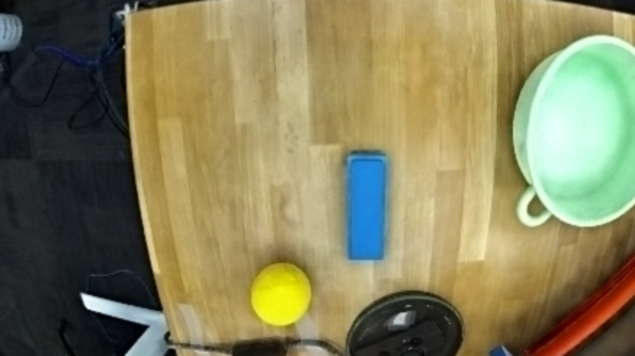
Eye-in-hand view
> What's the actual width across the blue block?
3.0 centimeters
> how far away is the blue block @ (369, 237) from the light green pot @ (592, 87)
25.0 centimeters
> I want to know how far the blue block is from the camera.
29.7 centimeters
